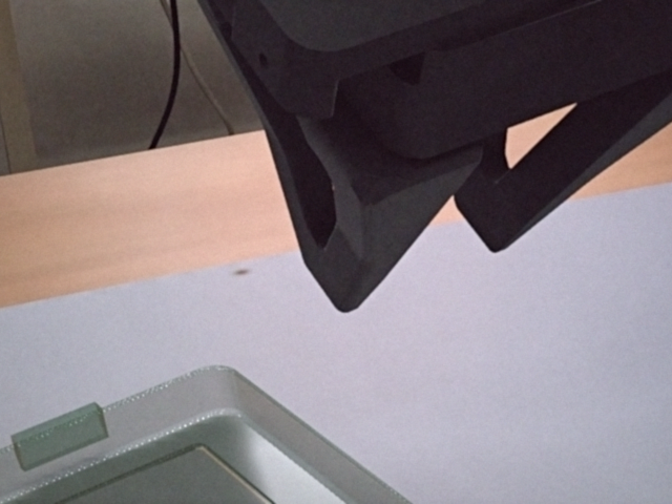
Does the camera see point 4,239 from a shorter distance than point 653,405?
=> no
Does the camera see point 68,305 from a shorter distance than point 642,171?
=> yes
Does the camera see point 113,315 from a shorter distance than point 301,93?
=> no
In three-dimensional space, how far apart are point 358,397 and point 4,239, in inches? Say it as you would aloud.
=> six inches
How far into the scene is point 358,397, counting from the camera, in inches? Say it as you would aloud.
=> eighteen inches
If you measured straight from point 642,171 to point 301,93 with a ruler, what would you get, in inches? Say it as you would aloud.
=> thirteen inches
